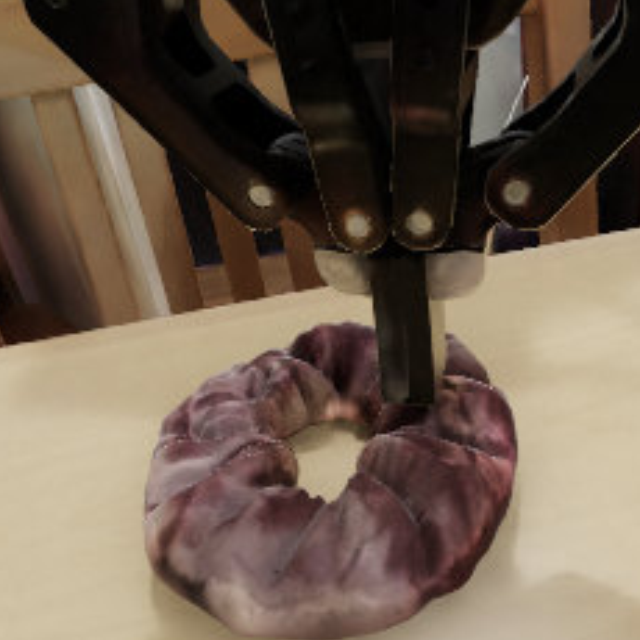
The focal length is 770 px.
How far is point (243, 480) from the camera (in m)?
0.180
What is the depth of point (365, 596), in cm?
15.2
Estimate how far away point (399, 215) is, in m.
0.144
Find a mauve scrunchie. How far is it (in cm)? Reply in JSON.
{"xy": [288, 549], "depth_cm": 16.6}
